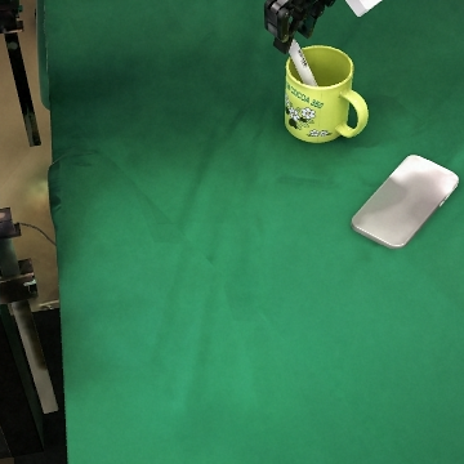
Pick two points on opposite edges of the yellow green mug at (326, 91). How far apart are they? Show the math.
Real span ≈ 12.3 cm
Edges: (326, 46), (326, 141)
Apparent span = 141 − 46 = 95 px
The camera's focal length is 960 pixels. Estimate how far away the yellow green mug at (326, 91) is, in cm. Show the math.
Distance from the camera = focal length × real span / apparent span = 960 × 12.3 / 95 = 124.3 cm
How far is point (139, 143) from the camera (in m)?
1.28
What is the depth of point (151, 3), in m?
1.48
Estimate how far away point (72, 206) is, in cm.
120.3
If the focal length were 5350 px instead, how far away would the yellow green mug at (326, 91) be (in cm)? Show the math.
Distance from the camera = focal length × real span / apparent span = 5350 × 12.3 / 95 = 692.7 cm
